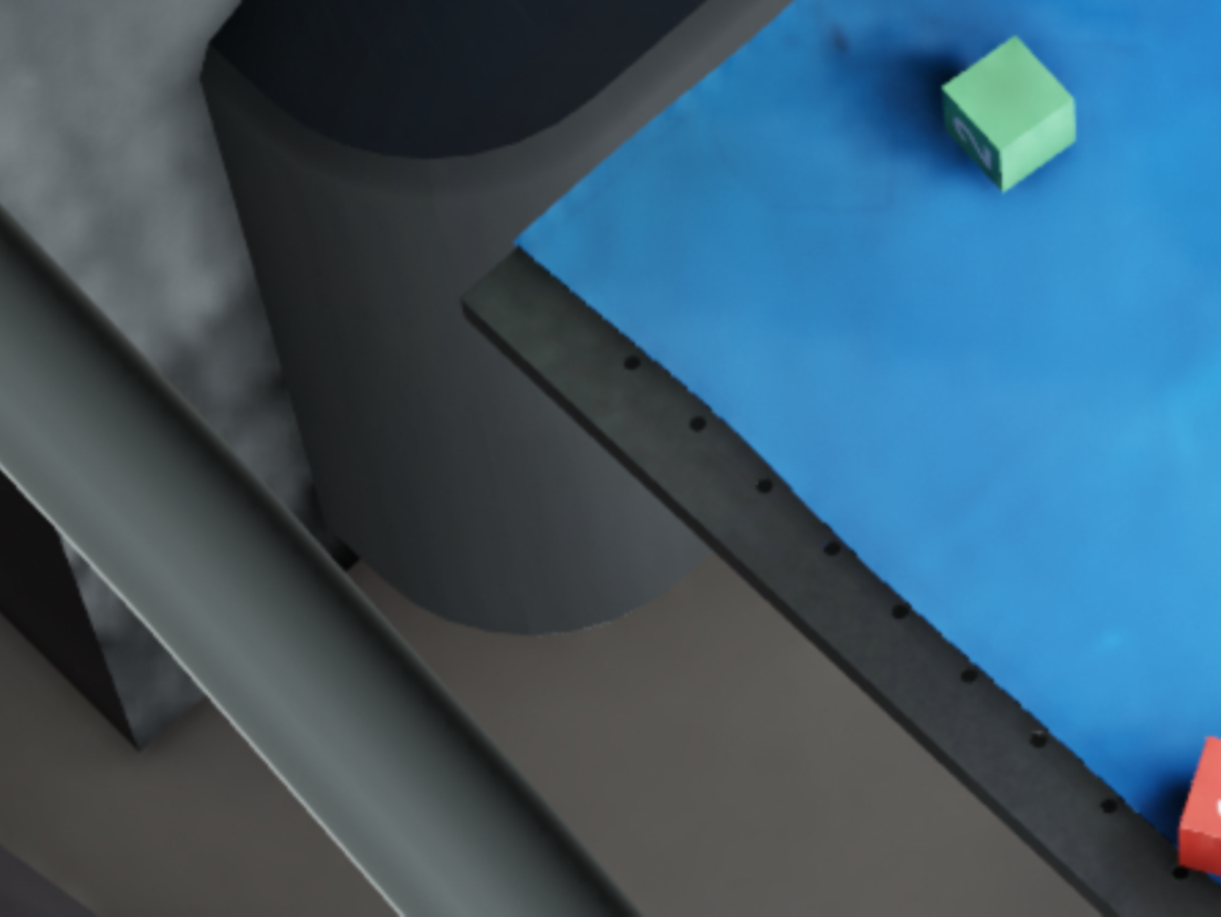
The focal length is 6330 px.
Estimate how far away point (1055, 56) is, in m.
1.964
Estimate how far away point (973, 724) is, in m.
1.861
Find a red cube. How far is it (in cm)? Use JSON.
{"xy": [1219, 825], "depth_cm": 180.9}
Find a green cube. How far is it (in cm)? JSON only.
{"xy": [992, 124], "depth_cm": 192.3}
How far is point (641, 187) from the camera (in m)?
1.949
